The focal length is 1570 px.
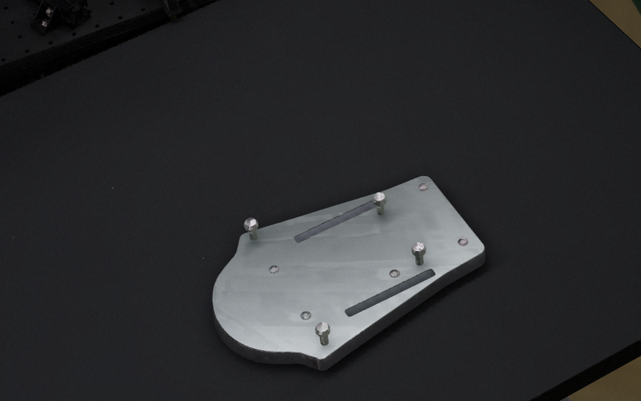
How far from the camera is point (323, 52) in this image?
72.62 inches

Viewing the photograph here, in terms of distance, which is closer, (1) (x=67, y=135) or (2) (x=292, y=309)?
(2) (x=292, y=309)

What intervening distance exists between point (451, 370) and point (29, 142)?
57.7 centimetres

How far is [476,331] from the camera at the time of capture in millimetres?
1562

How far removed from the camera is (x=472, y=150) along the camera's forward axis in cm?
172.1

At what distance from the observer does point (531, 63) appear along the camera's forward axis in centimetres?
180.0

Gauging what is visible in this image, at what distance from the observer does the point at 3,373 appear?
5.195 feet

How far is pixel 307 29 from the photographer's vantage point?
187.3 centimetres

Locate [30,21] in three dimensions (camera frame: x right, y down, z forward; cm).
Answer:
(-35.5, -21.9, 192.7)

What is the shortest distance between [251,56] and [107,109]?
0.594 feet

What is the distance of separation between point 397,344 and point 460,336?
0.063 metres

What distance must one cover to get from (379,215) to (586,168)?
233 millimetres

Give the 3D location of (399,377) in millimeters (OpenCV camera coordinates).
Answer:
(77, 173, 1534)

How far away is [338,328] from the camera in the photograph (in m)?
1.555

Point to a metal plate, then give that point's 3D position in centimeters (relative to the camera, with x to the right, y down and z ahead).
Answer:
(366, 243), at (4.8, 4.4, 162.2)

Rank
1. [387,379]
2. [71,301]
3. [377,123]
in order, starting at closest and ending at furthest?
[387,379] → [71,301] → [377,123]

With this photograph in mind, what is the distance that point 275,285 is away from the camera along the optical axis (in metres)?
1.597

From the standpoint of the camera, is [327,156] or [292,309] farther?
[327,156]
